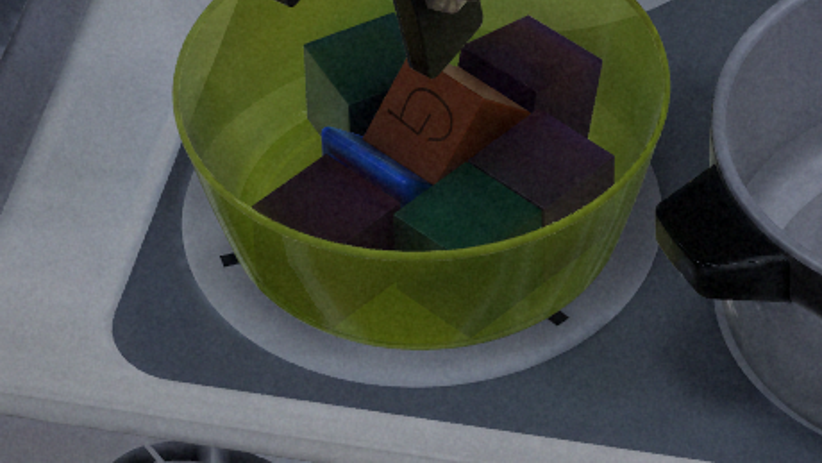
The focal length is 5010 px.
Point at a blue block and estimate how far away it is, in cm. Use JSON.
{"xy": [361, 161], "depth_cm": 119.7}
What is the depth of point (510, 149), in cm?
120.7
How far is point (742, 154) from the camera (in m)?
1.208
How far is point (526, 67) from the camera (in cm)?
122.4
